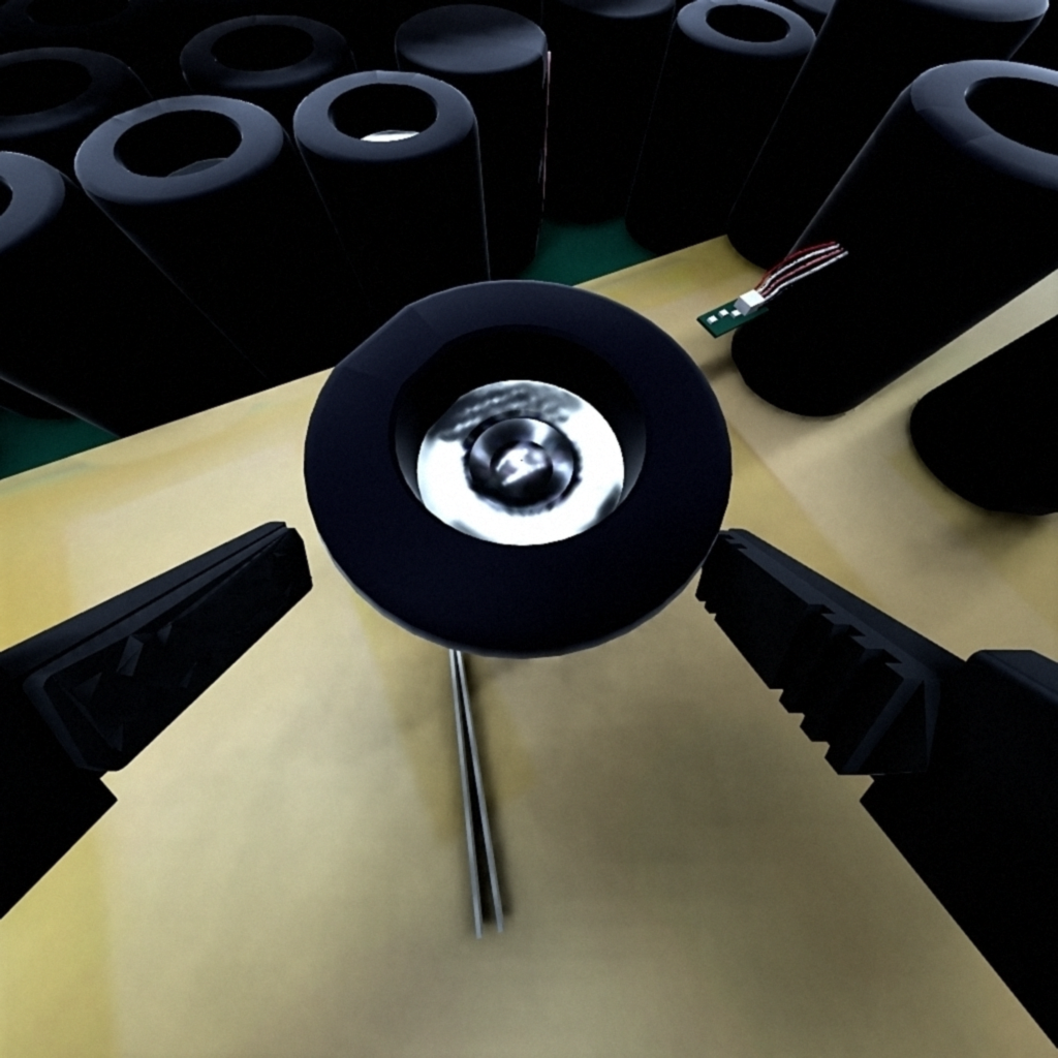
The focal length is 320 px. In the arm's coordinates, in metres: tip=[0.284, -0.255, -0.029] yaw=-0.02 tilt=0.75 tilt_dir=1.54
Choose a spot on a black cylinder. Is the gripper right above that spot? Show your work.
Black cylinder: pixel (159, 159)
Spot straight below the gripper: (510, 563)
Gap right in the image: about -0.174 m
Gap up in the image: about 0.201 m
Image right, in the arm's axes = (cos(yaw), sin(yaw)) = (cos(-0.02), sin(-0.02)) = (1.000, -0.020)
Image up, in the arm's axes = (-sin(yaw), cos(yaw)) = (0.020, 1.000)
Move = gap right * image right + gap up * image up = -0.174 * (1.000, -0.020) + 0.201 * (0.020, 1.000) = (-0.170, 0.204) m
New position = tip + move = (0.284, -0.255) + (-0.170, 0.204) = (0.114, -0.051) m
Length of the move = sqrt((-0.170)^2 + 0.204^2) = 0.266 m
Lined up (within 0.02 m)? 0.266 >= 0.02, so no
